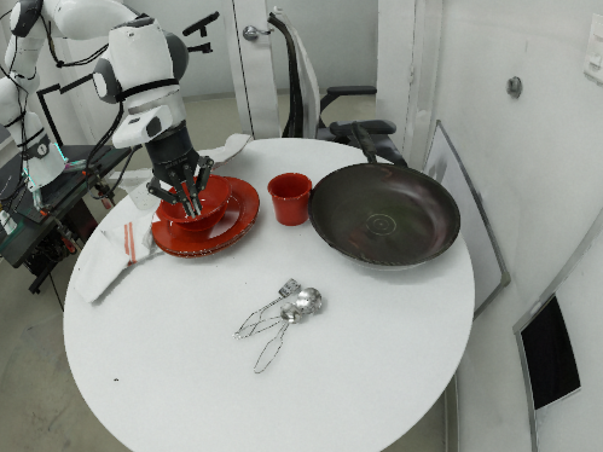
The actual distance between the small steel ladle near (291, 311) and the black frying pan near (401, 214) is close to 13 in.
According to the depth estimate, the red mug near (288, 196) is 27 in from the camera.
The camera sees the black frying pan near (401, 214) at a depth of 25 in.
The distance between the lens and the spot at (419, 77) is 54 in.
